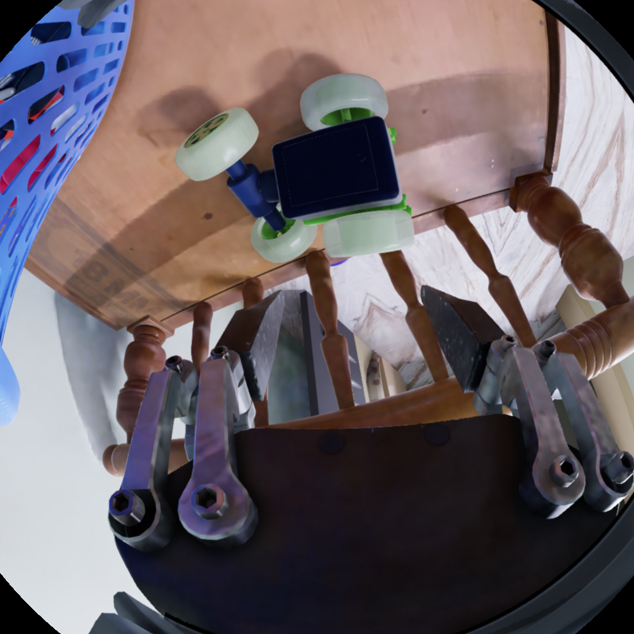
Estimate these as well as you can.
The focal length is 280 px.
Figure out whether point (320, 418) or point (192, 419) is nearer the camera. point (192, 419)
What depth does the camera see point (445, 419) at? 0.209 m
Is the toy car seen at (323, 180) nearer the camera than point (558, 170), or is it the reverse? the toy car seen at (323, 180)
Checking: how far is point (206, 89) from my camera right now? 0.182 m
